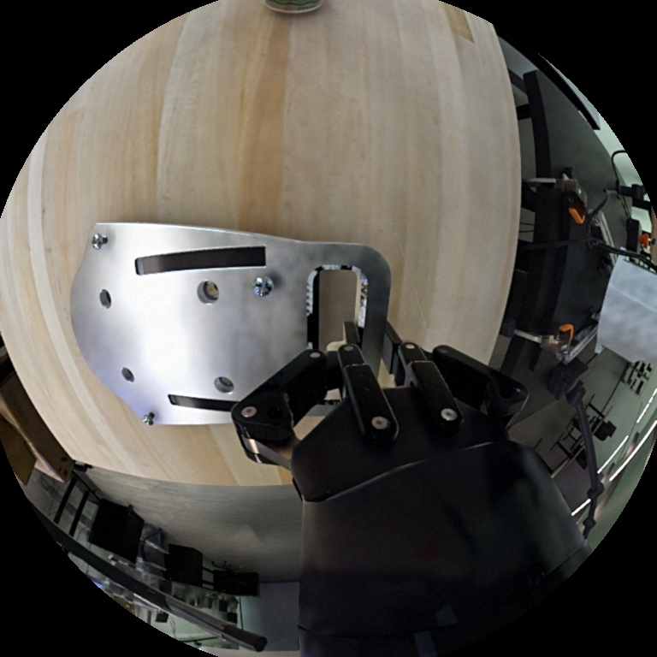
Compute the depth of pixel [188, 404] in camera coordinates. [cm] About 16.7 cm
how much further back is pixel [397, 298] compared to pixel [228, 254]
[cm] About 8.1 cm
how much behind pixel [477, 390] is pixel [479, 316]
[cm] About 12.5 cm
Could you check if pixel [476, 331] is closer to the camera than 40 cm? Yes
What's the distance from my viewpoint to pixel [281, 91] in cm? About 11.5 cm
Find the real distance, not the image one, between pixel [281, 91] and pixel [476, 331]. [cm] About 30.6 cm
